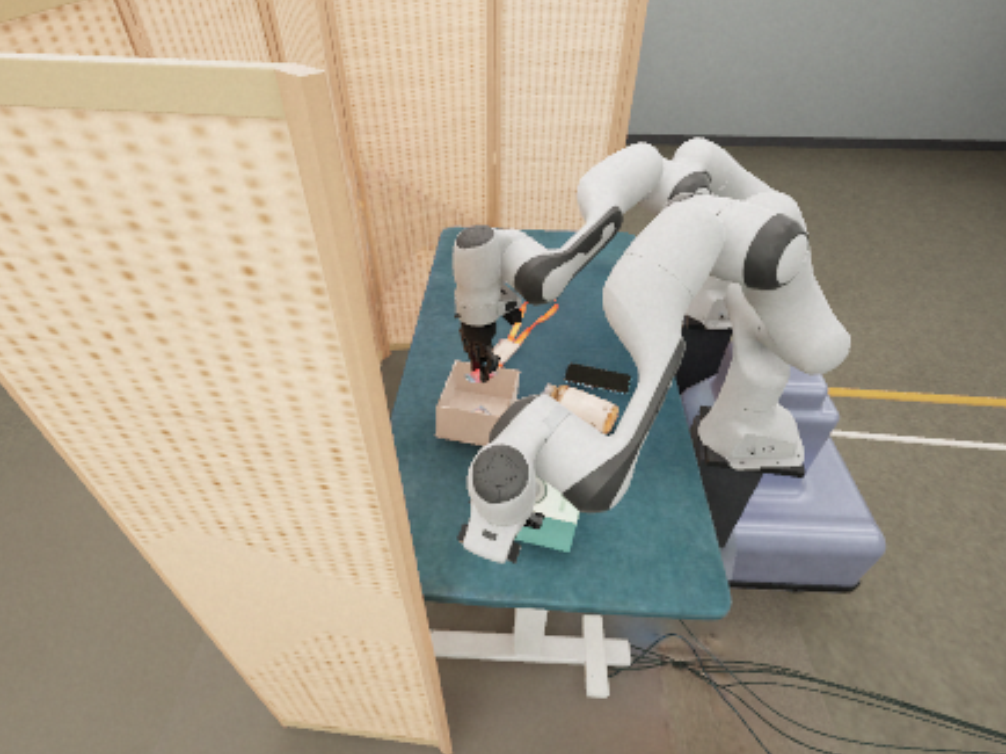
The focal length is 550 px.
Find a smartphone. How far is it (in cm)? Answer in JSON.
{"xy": [580, 377], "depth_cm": 141.4}
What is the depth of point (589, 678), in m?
1.545
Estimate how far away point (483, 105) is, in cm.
193.6
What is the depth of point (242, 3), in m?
1.160
